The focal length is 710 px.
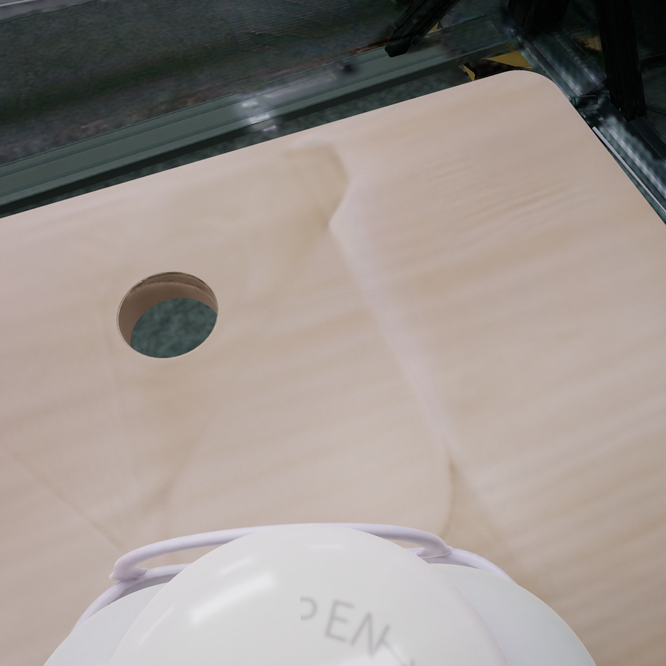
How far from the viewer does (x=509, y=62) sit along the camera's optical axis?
1.359m

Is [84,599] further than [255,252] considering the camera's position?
No

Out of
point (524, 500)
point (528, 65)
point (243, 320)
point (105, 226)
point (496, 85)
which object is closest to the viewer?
point (524, 500)

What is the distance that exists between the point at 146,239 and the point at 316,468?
6.05 inches

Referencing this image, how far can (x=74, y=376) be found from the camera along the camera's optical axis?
0.333 metres

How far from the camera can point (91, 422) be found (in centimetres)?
32.2

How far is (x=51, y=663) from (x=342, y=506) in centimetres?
19.6

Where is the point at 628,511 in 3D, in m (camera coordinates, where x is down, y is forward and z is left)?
(0.077, 0.305, -0.128)

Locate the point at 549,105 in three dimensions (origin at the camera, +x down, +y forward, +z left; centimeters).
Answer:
(-13.6, 42.1, -12.9)

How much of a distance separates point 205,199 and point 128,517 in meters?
0.174

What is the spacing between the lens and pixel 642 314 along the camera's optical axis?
352 millimetres

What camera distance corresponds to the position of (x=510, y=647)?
0.111 metres

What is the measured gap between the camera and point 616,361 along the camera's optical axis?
0.340 metres

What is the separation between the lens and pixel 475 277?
36.2cm

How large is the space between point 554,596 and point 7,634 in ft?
0.721

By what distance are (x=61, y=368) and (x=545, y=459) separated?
22.9 centimetres

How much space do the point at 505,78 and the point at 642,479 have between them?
0.830 feet

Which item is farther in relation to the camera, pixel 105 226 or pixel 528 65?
pixel 528 65

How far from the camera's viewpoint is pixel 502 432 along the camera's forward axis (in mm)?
322

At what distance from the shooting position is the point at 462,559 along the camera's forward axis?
0.204 metres

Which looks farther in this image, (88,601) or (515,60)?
(515,60)

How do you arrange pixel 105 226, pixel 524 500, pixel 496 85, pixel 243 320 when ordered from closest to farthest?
pixel 524 500
pixel 243 320
pixel 105 226
pixel 496 85

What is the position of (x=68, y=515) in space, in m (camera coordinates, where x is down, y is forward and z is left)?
(0.078, 0.302, 0.113)
